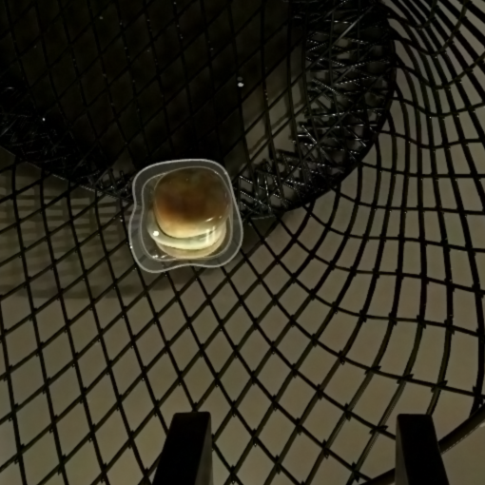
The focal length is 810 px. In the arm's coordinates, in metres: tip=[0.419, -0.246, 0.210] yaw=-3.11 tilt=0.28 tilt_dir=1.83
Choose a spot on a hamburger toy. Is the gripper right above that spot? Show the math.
Hamburger toy: at (209, 226)
Spot straight below the gripper: (285, 162)
Error right in the picture ≈ -0.024 m
Error up in the picture ≈ -0.005 m
Picture right, in the arm's axes = (cos(yaw), sin(yaw)) = (cos(-3.11), sin(-3.11)) = (-1.000, -0.032)
Picture up, in the arm's axes = (-sin(yaw), cos(yaw)) = (0.032, -1.000)
Move = error right × picture right + error up × picture up = -0.024 × (-1.000, -0.032) + (-0.005) × (0.032, -1.000) = (0.024, 0.006) m
Target = tip + move = (0.419, -0.246) + (0.024, 0.006) = (0.443, -0.240) m
Length of the move = √(0.024² + 0.006²) = 0.025 m
Lined up (within 0.02 m)? 0.025 ≥ 0.02, so no
